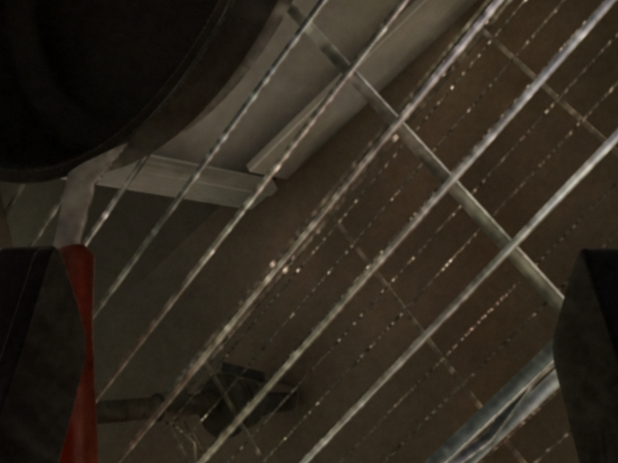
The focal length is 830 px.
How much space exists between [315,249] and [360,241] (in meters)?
0.28

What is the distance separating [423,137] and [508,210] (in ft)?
0.52

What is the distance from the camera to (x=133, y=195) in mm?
1473

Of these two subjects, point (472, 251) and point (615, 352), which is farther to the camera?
point (472, 251)

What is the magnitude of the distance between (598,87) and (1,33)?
0.72m

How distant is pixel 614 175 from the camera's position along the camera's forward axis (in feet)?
3.04

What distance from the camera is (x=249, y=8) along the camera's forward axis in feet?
0.90

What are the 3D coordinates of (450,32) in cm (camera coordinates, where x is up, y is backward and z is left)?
(26.1, -108.1, -18.5)

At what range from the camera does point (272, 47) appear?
991 millimetres

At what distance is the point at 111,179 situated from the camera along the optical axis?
1.06 metres

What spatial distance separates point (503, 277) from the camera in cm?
100.2

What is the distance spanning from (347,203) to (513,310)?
0.29 meters

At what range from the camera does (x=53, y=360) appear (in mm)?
104

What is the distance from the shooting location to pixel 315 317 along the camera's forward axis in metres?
1.18

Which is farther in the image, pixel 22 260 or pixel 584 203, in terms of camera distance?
pixel 584 203

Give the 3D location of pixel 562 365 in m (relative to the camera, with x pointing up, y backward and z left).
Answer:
(-0.018, -0.114, -0.035)

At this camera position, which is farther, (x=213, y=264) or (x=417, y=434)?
(x=213, y=264)

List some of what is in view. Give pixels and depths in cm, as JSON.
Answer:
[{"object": "wire rack", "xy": [233, 396], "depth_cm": 103.9}]
